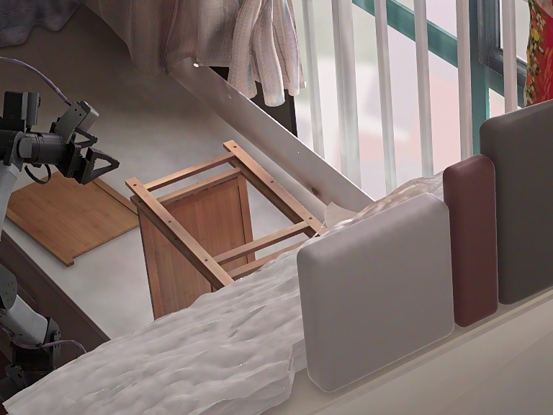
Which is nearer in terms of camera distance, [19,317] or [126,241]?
[19,317]

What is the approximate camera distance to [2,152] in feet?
11.909

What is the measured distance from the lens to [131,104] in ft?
15.732

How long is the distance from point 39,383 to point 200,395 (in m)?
0.271

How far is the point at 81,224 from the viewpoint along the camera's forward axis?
4.404 m

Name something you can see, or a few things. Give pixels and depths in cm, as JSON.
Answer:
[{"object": "light grey rounded slab", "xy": [362, 288], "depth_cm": 292.4}]

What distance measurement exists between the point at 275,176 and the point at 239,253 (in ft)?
2.759

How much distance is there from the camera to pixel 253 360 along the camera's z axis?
2985mm

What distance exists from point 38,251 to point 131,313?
31.5cm

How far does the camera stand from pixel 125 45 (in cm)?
501.9

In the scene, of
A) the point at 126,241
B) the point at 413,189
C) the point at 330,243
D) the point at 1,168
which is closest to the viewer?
the point at 330,243

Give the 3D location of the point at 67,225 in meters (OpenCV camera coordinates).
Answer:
(-0.443, 0.039, 4.404)

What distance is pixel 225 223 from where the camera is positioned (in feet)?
13.059

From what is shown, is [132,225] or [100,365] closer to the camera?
[100,365]

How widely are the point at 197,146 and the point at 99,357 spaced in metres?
1.610

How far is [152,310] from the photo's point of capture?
13.611ft

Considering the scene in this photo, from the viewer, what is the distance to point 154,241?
391.2cm

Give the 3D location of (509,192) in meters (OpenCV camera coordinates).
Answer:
(0.336, -0.022, 3.002)
